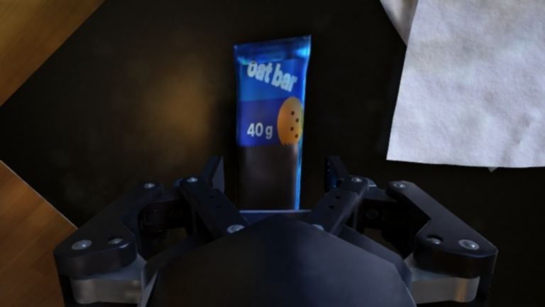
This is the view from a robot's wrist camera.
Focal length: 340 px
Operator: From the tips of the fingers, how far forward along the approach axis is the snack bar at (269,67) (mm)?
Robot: It's 9 mm.
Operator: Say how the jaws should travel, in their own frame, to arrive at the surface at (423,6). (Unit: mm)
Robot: 85 mm right, 94 mm up and 14 mm forward in the hand's frame.
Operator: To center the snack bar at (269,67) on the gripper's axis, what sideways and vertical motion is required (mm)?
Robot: The sideways and vertical offset from the gripper's axis to the snack bar at (269,67) is 3 mm left and 60 mm up.
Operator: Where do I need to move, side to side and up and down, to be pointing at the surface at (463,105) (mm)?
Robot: The move is 119 mm right and 37 mm up.
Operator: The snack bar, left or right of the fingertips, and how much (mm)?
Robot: About 3 mm left, I think.
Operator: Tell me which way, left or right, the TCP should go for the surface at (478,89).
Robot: I'm going with right.
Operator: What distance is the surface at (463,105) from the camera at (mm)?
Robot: 216 mm, roughly.
